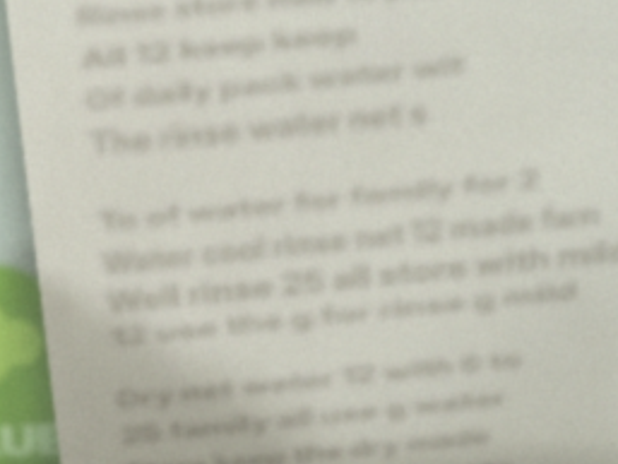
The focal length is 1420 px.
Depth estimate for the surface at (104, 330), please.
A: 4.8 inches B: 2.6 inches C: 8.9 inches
A

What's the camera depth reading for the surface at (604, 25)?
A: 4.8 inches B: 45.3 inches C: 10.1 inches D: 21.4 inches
A

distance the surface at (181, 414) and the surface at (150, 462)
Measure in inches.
0.2 inches.

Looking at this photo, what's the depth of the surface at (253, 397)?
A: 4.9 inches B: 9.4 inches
A

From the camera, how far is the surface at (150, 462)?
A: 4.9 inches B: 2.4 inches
A

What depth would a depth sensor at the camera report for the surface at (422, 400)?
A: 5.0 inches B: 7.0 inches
A

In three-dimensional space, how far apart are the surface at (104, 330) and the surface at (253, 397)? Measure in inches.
0.6 inches.

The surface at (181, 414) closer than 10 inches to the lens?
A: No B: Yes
B

